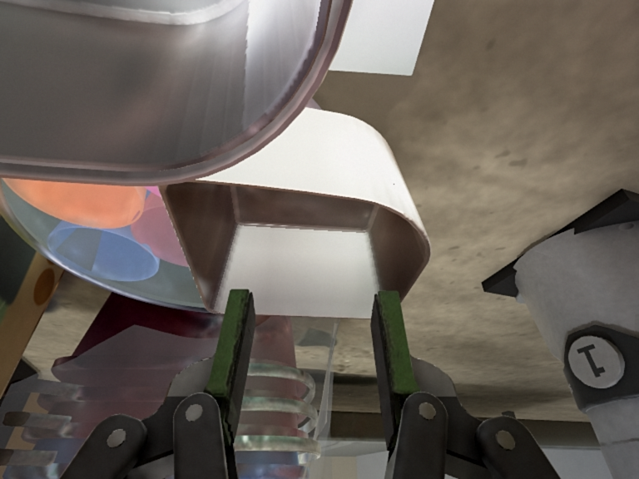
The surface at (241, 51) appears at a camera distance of 83 mm.
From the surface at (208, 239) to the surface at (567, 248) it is 324 mm.
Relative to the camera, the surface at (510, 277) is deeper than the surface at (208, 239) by 220 mm.
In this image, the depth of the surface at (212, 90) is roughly 81 mm.
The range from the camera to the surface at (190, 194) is 129 mm.
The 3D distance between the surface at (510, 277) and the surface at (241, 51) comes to 385 mm.
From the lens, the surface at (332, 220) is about 206 mm away.
